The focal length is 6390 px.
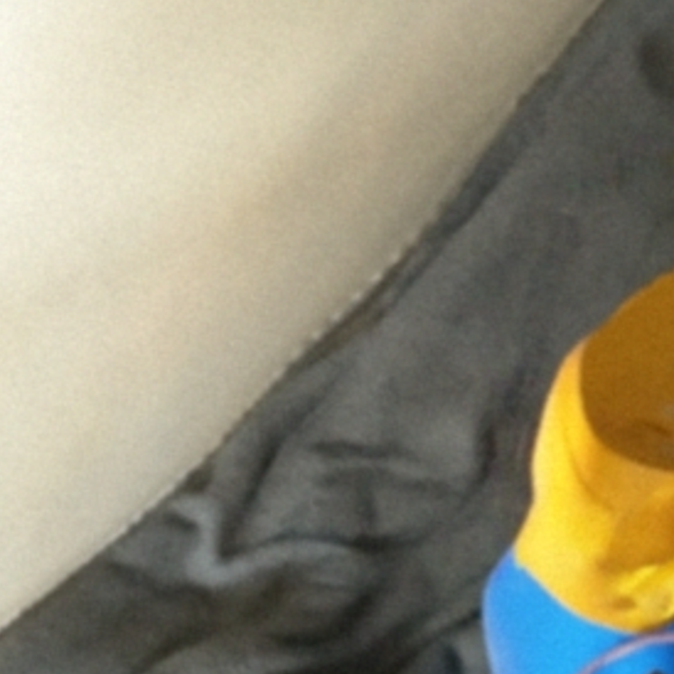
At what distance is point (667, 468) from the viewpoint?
4.428 metres

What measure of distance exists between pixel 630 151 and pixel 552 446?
54.6 centimetres

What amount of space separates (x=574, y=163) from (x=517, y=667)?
544 mm

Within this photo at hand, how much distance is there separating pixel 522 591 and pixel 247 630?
0.250 metres

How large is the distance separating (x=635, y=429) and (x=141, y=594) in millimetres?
456

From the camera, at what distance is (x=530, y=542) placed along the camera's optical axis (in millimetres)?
4540

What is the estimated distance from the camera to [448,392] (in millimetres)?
4872

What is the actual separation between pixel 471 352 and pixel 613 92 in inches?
10.62

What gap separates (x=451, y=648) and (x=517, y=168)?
42.6cm

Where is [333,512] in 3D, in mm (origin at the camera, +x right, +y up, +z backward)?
(-3, -132, -4788)

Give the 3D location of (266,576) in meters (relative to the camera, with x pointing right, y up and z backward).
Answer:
(-0.052, -0.177, -4.736)

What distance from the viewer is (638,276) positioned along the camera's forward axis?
4.950 m

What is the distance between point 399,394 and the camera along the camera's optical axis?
4857 millimetres

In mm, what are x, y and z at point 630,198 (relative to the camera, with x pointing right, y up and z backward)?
(229, 108, -4984)

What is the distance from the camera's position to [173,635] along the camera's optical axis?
4703mm

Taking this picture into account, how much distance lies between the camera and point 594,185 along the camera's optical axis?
16.365 ft

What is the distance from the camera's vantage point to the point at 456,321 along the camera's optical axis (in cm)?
490.3

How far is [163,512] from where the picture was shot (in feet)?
15.638
